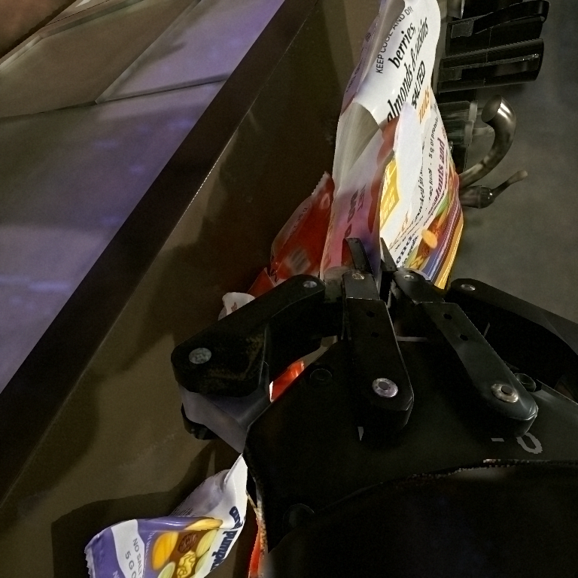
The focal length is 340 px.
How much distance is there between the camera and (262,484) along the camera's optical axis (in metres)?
0.064

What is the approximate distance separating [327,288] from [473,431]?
0.224 feet

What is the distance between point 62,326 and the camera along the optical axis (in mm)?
157

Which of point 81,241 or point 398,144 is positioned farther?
point 81,241

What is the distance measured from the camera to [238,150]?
209 mm

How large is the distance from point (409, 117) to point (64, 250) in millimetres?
208

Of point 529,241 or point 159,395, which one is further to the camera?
point 529,241

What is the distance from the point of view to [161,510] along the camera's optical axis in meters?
0.186

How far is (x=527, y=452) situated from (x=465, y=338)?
1.14 inches

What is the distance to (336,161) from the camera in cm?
23.7

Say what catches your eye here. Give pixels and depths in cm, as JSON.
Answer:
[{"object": "black rectangular block", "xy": [451, 69], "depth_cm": 100.1}, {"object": "snack pack", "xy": [286, 260], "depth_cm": 20.1}, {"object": "tap lever", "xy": [490, 197], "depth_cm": 76.8}]

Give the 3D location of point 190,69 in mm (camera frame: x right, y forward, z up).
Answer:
(-91, 315, 202)

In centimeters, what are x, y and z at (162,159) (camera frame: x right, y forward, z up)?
(-8.7, 23.5, 8.9)

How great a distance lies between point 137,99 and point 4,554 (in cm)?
33.3

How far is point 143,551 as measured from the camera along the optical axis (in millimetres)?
149

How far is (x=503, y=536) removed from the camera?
33 millimetres

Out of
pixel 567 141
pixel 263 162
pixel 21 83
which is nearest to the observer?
pixel 263 162

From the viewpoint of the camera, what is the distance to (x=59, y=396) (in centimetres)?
13.4
